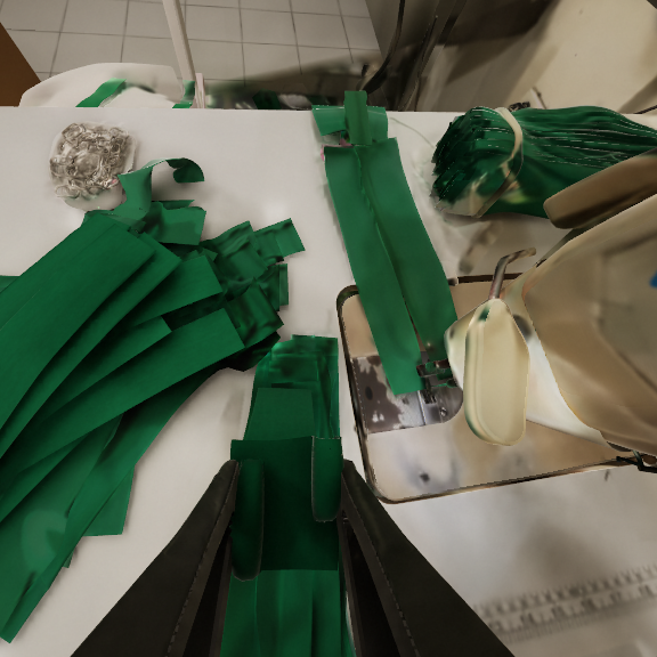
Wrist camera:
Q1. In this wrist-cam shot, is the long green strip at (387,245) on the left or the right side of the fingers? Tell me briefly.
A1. Pretty sure it's right.

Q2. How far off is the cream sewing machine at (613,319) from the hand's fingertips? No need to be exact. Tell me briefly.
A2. The fingertips are 0.12 meters from the cream sewing machine at (613,319).

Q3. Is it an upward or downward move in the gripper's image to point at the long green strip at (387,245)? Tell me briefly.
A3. That's a move up.

